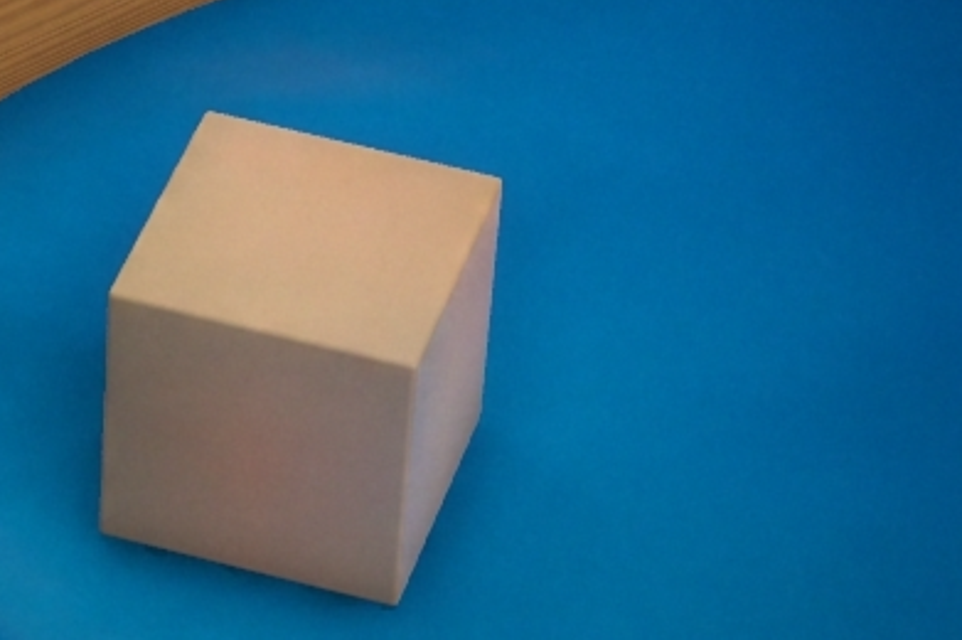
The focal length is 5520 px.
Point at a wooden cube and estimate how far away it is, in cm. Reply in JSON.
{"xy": [348, 299], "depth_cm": 51.0}
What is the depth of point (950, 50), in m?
0.60
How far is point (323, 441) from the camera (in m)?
0.51
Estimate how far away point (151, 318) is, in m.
0.51
